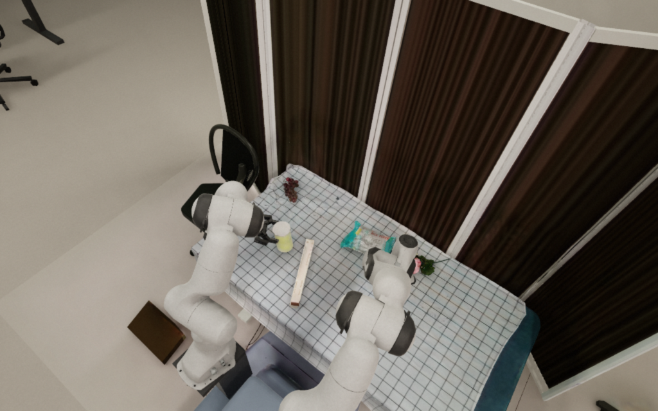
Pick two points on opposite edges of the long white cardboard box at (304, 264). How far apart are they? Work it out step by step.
True size ~ 33.1 cm
Edges: (294, 308), (311, 239)
Size in the image = sqrt((311 - 294)**2 + (308 - 239)**2) = 71 px
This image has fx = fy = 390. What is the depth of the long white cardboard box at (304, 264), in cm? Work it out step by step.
Distance from the camera = focal length * true size / size in the image = 390 * 33.1 / 71 = 181.8 cm
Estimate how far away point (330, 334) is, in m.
1.575
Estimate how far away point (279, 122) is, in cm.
208.0
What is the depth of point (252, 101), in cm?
214.1
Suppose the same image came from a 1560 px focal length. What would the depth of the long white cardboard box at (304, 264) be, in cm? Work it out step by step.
Distance from the camera = focal length * true size / size in the image = 1560 * 33.1 / 71 = 727.3 cm
